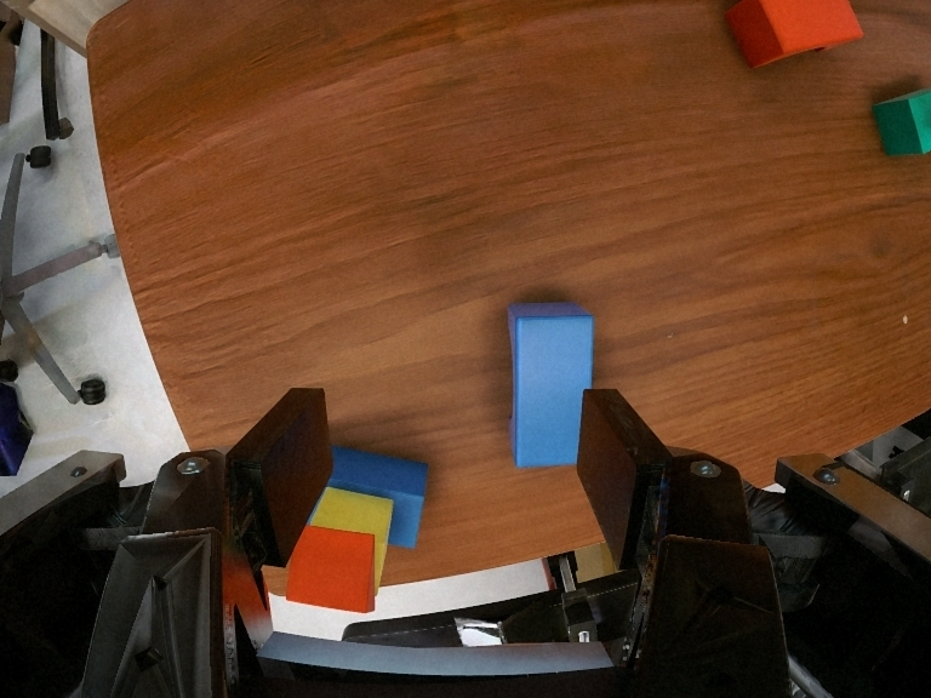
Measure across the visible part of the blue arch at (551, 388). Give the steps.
Real size ≈ 6.3 cm
Edges: (550, 303), (552, 465)
Apparent size = √((552 − 550)² + (465 − 303)²) = 162 px
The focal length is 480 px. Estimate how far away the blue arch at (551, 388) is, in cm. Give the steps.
Depth = focal length × real size / apparent size = 480 × 6.3 / 162 = 18.7 cm
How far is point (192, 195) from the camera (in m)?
0.18
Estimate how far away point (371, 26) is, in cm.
16.4
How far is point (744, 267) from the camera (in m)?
0.19
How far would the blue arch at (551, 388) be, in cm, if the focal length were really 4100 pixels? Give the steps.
Depth = focal length × real size / apparent size = 4100 × 6.3 / 162 = 159.4 cm
